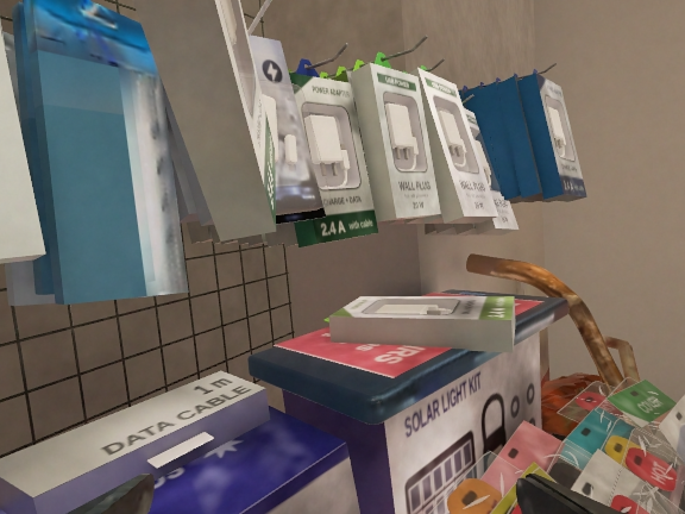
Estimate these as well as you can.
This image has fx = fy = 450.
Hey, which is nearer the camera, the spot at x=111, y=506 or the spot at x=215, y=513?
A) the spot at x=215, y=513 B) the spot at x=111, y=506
B)
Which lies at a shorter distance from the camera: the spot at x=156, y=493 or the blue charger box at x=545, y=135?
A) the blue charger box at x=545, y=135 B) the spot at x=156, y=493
B)
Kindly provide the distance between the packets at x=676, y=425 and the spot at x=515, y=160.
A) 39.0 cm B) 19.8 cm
A)
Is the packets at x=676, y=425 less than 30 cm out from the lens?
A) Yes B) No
B)
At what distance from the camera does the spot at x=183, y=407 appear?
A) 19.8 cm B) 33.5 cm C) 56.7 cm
B)
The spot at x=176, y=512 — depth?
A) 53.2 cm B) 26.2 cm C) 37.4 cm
B)
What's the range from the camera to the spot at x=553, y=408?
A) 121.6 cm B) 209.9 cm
A)
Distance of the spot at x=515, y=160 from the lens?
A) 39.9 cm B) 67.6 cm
B)
